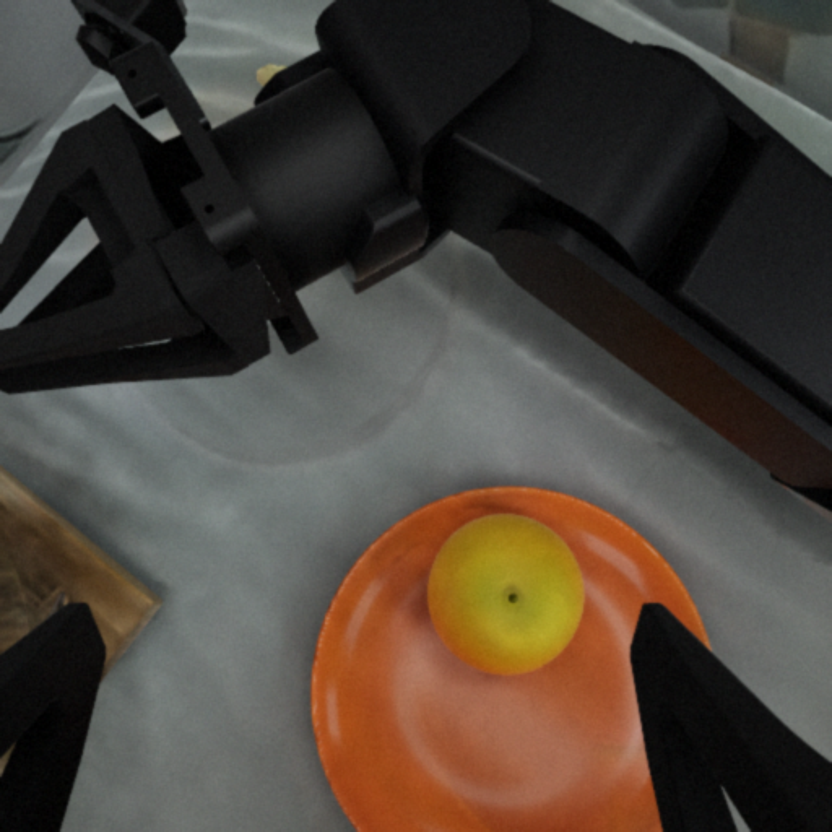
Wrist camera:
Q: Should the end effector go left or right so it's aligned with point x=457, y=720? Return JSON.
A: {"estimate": "right"}
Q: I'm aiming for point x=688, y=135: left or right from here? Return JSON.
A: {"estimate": "right"}
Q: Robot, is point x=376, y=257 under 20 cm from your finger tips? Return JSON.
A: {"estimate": true}
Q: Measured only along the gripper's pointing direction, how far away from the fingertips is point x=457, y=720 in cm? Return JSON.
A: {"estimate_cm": 12.2}
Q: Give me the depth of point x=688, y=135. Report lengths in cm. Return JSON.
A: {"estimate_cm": 20.5}
